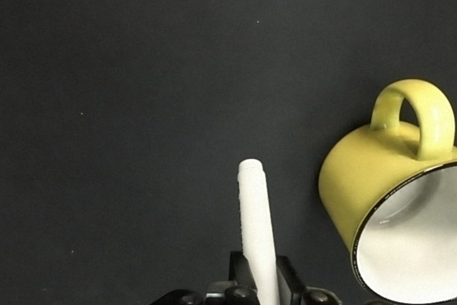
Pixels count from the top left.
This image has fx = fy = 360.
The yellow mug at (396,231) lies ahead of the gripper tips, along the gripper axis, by ten centimetres.
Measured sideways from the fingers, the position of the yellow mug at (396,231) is twelve centimetres right.
